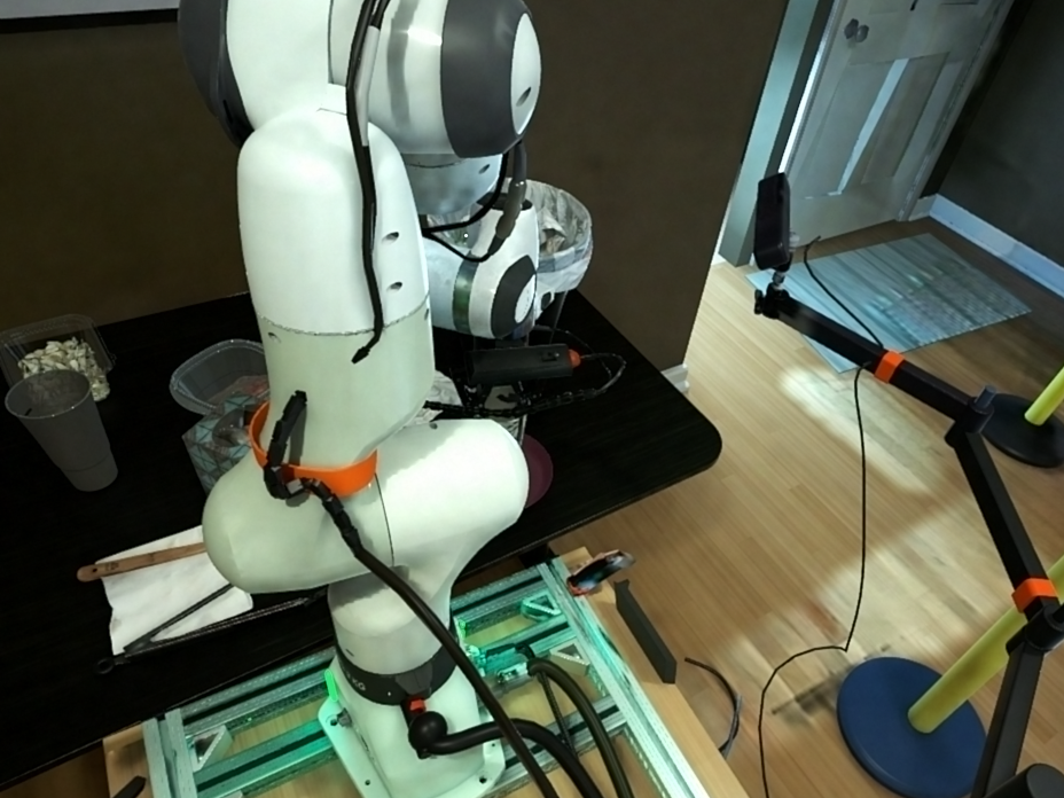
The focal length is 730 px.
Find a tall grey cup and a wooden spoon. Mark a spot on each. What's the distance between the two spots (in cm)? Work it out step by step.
Tall grey cup: at (67, 401), depth ≈ 104.8 cm
Wooden spoon: at (175, 552), depth ≈ 102.3 cm
Difference in the image plane ≈ 27.1 cm
Depth difference = 104.8 − 102.3 = 2.5 cm
Distance = √(difference in the image plane² + depth difference²) = √(27.1² + 2.5²) = 27.2 cm
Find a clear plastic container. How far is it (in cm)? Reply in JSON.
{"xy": [64, 328], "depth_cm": 125.5}
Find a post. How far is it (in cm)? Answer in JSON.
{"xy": [931, 738], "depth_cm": 169.8}
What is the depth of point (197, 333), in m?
1.360
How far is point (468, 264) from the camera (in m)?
0.810
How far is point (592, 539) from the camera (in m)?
2.038
